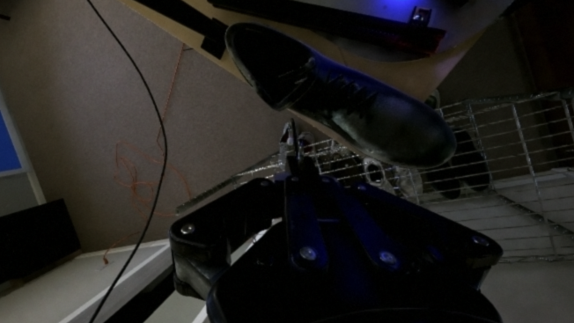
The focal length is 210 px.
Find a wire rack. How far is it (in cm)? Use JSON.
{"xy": [561, 94], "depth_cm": 45.9}
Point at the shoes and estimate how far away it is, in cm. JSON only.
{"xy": [255, 49], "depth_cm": 31.3}
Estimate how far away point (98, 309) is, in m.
0.250
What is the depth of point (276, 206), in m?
0.116
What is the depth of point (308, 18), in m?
0.285
